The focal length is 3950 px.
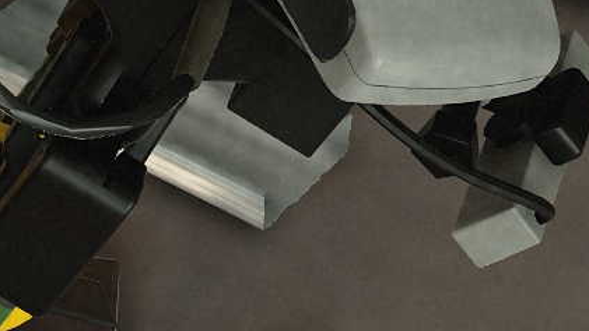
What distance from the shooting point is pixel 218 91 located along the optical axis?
1.250 metres

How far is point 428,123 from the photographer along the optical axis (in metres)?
1.013

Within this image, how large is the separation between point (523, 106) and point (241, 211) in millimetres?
185

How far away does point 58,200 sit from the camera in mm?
1010

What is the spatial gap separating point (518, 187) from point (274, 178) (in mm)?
221

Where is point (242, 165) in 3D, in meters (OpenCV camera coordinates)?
(-0.016, 0.000, 1.224)

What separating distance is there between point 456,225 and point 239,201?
0.186 meters

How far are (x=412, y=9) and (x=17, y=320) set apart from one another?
20.5 centimetres

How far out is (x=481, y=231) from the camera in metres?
1.020

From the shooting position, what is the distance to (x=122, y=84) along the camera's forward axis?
1027 mm

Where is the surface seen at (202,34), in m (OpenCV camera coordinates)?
(-0.023, -0.032, 0.964)

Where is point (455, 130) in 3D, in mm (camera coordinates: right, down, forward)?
(41, -9, 1008)

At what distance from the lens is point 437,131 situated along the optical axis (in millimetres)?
1007

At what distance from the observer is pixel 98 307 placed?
114.0 cm

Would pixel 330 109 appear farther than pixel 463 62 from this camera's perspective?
Yes

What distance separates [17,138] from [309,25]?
123 mm

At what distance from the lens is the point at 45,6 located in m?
1.277

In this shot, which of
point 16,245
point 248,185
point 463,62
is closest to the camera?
point 463,62

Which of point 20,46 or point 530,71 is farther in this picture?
point 20,46

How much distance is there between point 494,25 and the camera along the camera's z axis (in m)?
0.967

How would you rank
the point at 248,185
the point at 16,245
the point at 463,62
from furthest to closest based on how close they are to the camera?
the point at 248,185, the point at 16,245, the point at 463,62

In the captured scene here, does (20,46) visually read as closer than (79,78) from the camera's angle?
No
